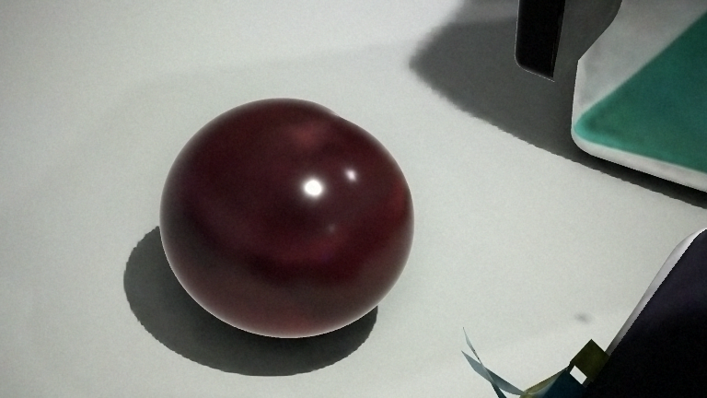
Euclidean distance the dark red plum at (321, 205) to the surface at (191, 158)	3.1 centimeters
the dark red plum at (321, 205) camera range	47.3 centimeters
the surface at (541, 164) / the surface at (76, 334) distance	12.9 centimeters
Euclidean the surface at (201, 94)–the surface at (585, 197)	9.6 centimeters
